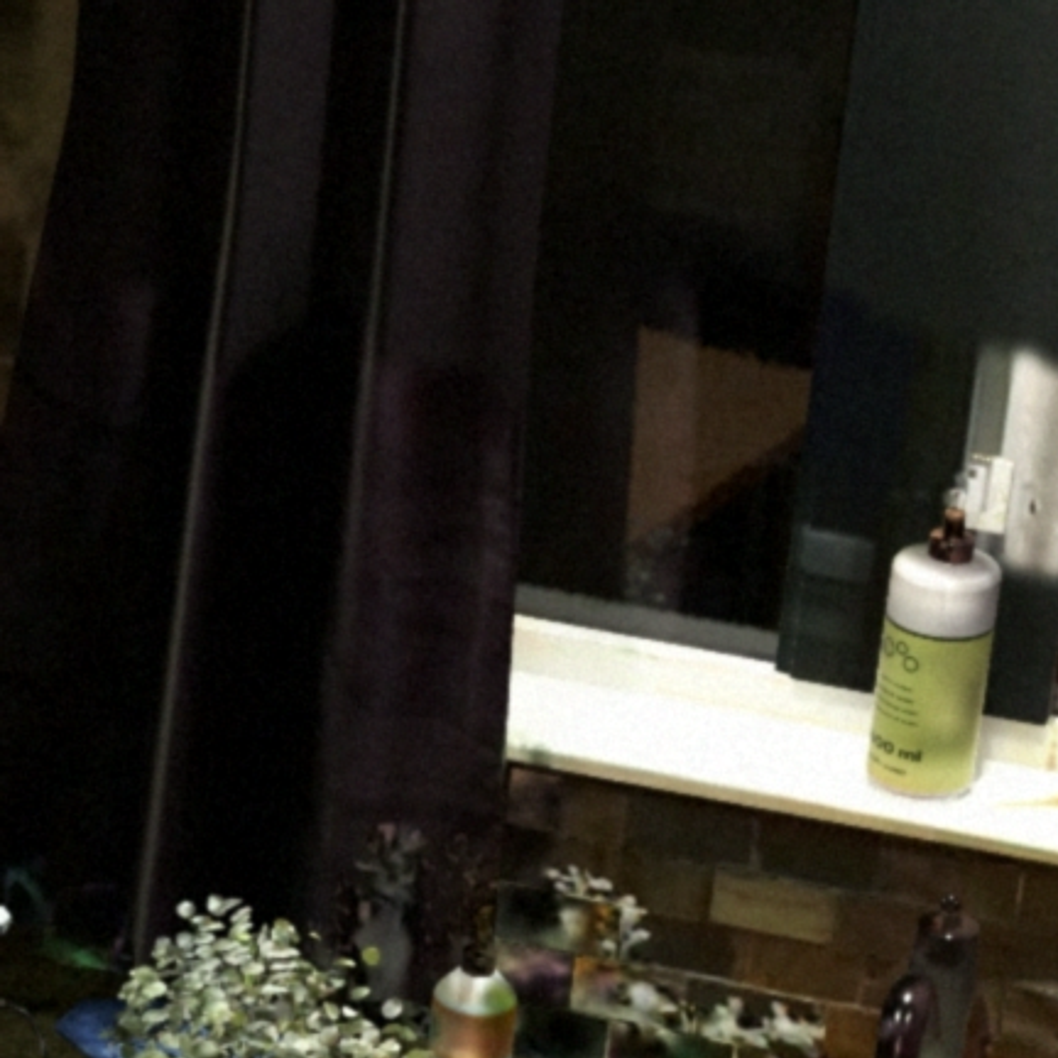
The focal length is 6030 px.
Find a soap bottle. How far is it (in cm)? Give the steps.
Position in the image: (919, 733)
Endpoints: (914, 798), (955, 507)
Size in the image = sqrt((955 - 914)^2 + (798 - 507)^2) = 294 px
True size ≈ 22.5 cm
Depth = focal length * true size / size in the image = 6030 * 22.5 / 294 = 461.5 cm
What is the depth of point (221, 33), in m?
4.32
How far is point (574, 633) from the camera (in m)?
4.62
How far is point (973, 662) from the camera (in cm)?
447.4
